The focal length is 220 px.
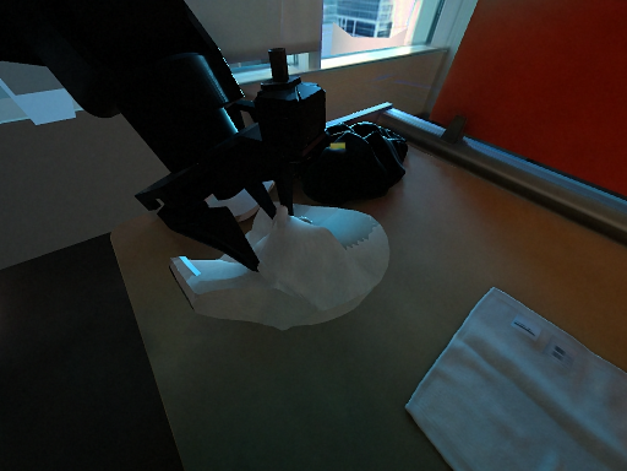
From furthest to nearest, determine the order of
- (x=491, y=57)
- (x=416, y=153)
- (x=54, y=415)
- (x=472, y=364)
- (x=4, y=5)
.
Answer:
(x=54, y=415)
(x=416, y=153)
(x=491, y=57)
(x=472, y=364)
(x=4, y=5)

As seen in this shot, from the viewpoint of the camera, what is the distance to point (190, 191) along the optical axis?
0.577ft

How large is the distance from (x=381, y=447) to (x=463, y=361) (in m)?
0.177

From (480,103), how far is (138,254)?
960mm

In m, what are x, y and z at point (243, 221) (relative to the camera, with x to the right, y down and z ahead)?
(-0.169, -0.034, 0.535)

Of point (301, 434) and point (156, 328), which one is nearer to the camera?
point (301, 434)

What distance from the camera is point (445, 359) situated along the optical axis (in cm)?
34.7

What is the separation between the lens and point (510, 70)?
0.565m

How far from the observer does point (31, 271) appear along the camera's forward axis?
1.249 m

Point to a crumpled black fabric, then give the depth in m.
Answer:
(348, 158), 0.538 m

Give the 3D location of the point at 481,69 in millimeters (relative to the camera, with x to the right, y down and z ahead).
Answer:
(458, -451, 605)

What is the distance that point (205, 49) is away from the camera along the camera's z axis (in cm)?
14.0

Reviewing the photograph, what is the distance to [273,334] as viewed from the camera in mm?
369

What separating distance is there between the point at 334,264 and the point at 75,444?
4.278ft

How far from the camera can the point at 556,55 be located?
49.9cm

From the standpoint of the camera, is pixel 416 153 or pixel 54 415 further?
pixel 54 415

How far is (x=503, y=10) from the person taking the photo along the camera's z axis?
52.7 cm

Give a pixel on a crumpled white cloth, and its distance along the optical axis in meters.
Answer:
[307, 276], 0.178 meters

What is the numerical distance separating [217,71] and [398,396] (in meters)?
0.421
